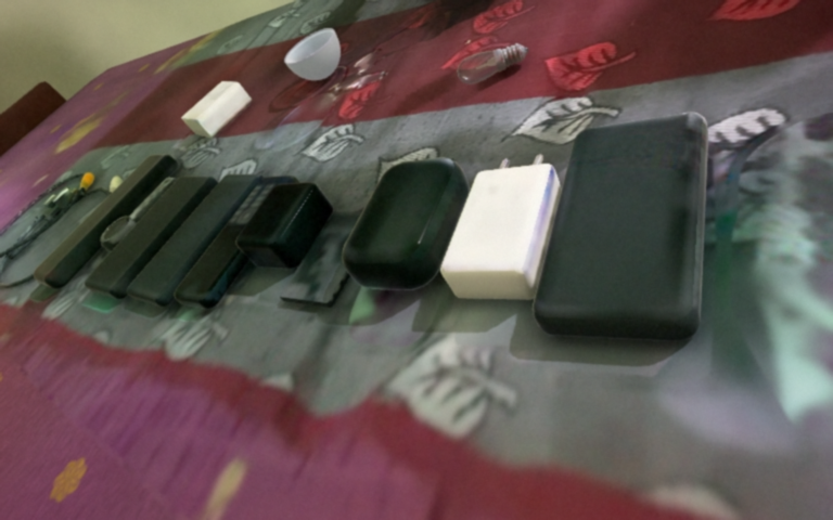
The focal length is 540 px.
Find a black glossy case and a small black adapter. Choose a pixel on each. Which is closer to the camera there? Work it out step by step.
Black glossy case: pixel (382, 238), depth ≈ 29.1 cm
Small black adapter: pixel (302, 221), depth ≈ 36.0 cm
Comparison: 29.1 < 36.0
Answer: black glossy case
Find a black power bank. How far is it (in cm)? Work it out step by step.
Pixel: (597, 271)
Edge pixels: (553, 221), (703, 228)
Size in the image = √((703 - 553)² + (228 - 221)²) = 150 px
Physical size ≈ 6.4 cm
Depth = focal length × physical size / size in the image = 540 × 6.4 / 150 = 23.0 cm
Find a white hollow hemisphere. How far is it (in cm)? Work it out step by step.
Pixel: (311, 57)
Edge pixels: (290, 69), (339, 45)
Size in the image = √((339 - 290)² + (69 - 45)²) = 55 px
Physical size ≈ 5.5 cm
Depth = focal length × physical size / size in the image = 540 × 5.5 / 55 = 54.0 cm
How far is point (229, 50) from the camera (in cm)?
81.2
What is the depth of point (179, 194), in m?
0.50
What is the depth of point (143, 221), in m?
0.50
